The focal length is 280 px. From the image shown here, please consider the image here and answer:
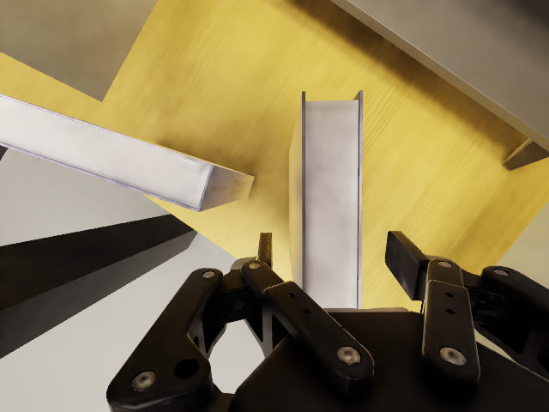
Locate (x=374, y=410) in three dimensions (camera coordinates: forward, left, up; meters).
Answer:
(0.061, -0.022, -0.046)

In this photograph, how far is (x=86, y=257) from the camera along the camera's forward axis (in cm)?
52.9

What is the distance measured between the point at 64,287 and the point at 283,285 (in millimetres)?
497

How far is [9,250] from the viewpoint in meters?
0.43

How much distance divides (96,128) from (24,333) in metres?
0.42

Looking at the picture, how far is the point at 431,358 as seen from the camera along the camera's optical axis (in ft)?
0.22

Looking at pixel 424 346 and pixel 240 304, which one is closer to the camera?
pixel 424 346

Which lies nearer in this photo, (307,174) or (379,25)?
(307,174)

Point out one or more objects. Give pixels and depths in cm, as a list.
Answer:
- dark book (334, 279): 17.1 cm
- grey book (142, 170): 19.0 cm

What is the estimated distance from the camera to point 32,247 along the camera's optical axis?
0.47 metres

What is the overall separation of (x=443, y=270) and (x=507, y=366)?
4.3 cm

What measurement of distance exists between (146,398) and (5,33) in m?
0.26

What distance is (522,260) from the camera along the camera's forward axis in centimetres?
27.1

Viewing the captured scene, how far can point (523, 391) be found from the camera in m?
0.07

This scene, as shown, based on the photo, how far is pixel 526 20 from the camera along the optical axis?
285mm

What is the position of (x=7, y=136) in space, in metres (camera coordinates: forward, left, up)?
(0.193, 0.187, 0.048)

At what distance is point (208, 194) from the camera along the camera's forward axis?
0.20 metres

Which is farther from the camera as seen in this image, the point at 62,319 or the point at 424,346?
the point at 62,319
